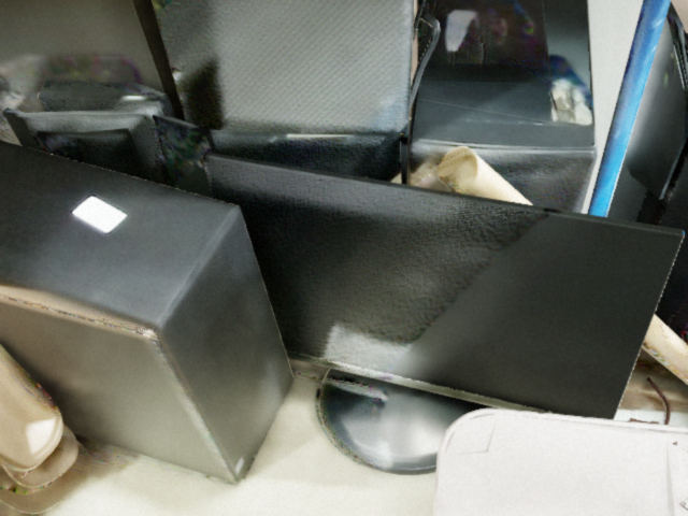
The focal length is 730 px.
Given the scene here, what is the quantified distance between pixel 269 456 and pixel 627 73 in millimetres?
584

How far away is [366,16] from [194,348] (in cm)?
33.4

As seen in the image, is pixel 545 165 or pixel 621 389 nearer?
pixel 545 165

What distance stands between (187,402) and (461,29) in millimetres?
483

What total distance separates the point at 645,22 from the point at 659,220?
0.261 meters

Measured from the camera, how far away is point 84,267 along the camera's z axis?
2.177 ft

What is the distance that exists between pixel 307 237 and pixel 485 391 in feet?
0.928

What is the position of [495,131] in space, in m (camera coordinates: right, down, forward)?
(0.143, -0.120, 0.694)

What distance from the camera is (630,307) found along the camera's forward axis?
679mm

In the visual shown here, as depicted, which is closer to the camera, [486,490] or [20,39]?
[486,490]

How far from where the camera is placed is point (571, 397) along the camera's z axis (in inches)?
31.58

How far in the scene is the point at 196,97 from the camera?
2.281 feet

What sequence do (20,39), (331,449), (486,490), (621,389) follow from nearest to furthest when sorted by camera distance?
(486,490)
(20,39)
(621,389)
(331,449)

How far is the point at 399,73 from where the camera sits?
25.40 inches

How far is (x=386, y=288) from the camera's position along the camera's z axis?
771 millimetres

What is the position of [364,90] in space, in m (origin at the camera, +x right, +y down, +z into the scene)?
(0.019, -0.152, 0.665)

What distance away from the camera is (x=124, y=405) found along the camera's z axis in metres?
0.781

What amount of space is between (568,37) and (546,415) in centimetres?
39.8

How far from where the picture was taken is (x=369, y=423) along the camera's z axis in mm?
885

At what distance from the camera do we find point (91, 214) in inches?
27.64

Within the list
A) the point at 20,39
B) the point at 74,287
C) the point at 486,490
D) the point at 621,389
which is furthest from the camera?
the point at 621,389

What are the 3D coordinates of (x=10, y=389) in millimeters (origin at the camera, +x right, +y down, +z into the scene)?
(-351, 138, 770)
